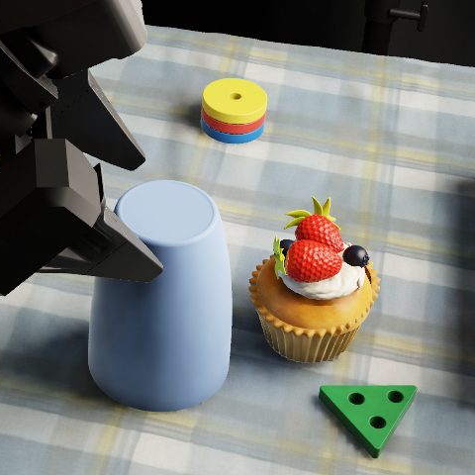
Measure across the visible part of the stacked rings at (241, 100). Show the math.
Physical span ≈ 4.3 cm
Opposite edges: (202, 100), (267, 100)
Span in the image = 267 - 202 = 65 px
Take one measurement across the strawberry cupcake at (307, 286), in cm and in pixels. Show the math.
Physical span ≈ 6.7 cm
Opposite edges: (260, 319), (364, 248)
Span in the image = √((364 - 260)² + (319 - 248)²) = 126 px
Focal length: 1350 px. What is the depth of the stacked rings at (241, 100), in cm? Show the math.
Depth = focal length · physical span / span in the image = 1350 · 4.3 / 65 = 89.3 cm
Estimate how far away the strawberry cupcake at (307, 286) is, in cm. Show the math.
Depth = focal length · physical span / span in the image = 1350 · 6.7 / 126 = 71.8 cm
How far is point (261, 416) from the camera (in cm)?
70.6
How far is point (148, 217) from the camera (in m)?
0.659
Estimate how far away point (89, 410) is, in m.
0.700
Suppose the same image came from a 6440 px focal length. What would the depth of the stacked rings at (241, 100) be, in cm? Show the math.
Depth = focal length · physical span / span in the image = 6440 · 4.3 / 65 = 426.0 cm
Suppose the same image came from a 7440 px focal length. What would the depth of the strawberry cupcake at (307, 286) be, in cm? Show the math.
Depth = focal length · physical span / span in the image = 7440 · 6.7 / 126 = 395.6 cm
